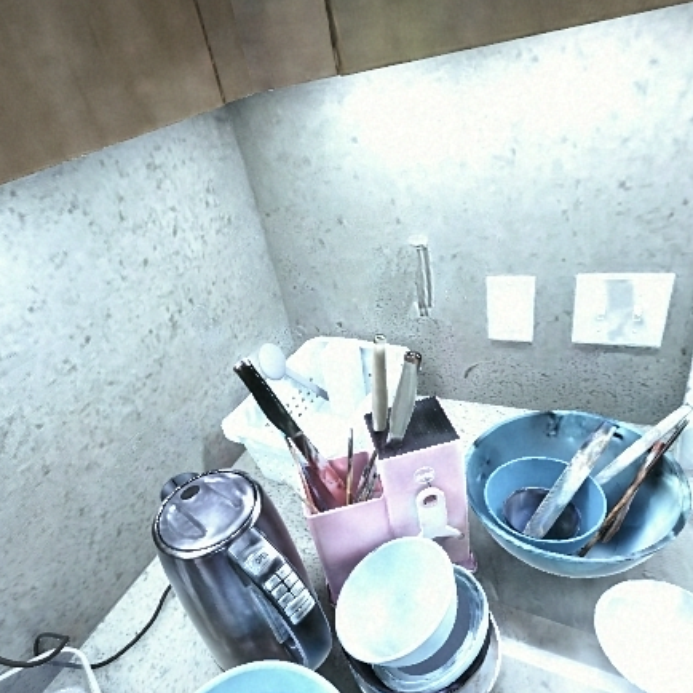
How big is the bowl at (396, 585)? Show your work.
Physical size ≈ 14.7 cm
Opposite edges: (396, 540), (396, 667)
Size in the image = 667 - 540 = 127 px
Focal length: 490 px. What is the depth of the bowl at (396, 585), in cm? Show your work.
Distance from the camera = focal length × physical size / size in the image = 490 × 14.7 / 127 = 56.7 cm
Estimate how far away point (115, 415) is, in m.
0.70
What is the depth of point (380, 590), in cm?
60.6
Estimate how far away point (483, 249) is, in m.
0.76
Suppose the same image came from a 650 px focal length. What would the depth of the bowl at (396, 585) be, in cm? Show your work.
Distance from the camera = focal length × physical size / size in the image = 650 × 14.7 / 127 = 75.2 cm
